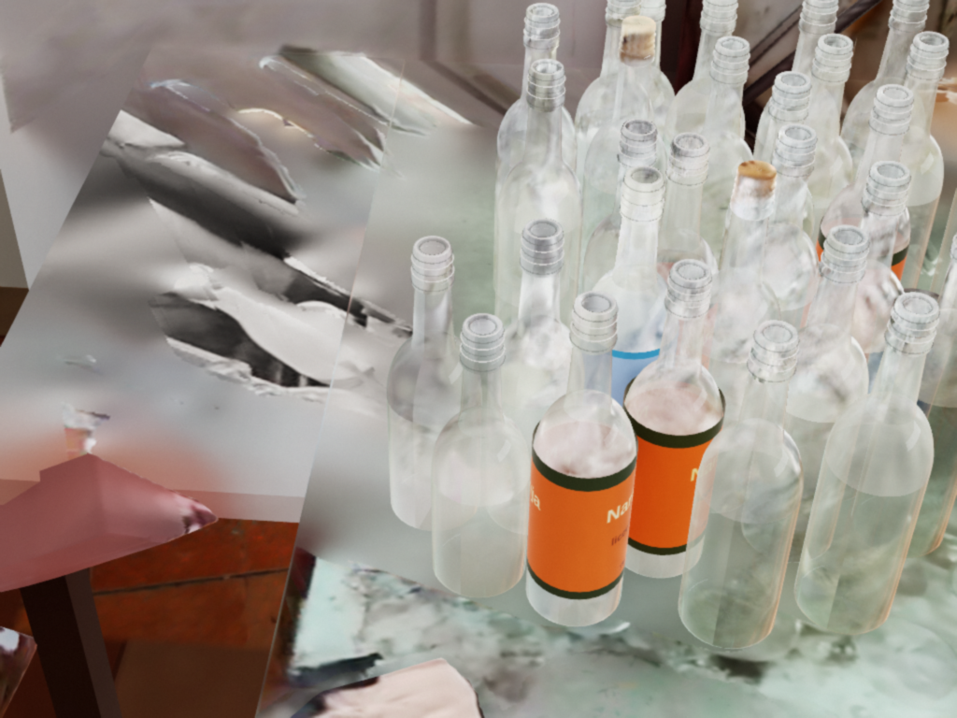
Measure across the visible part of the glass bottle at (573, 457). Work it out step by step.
Real size ≈ 7.0 cm
Endpoints: (531, 455), (636, 461)
Apparent size = √((636 − 531)² + (461 − 455)²) = 105 px
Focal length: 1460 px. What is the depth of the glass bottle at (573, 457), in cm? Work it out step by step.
Depth = focal length × real size ÷ apparent size = 1460 × 7.0 ÷ 105 = 97.3 cm
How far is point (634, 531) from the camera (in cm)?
107.4
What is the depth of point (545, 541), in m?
1.015
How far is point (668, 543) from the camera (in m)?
1.071
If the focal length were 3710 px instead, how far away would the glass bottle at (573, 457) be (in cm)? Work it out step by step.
Depth = focal length × real size ÷ apparent size = 3710 × 7.0 ÷ 105 = 247.3 cm
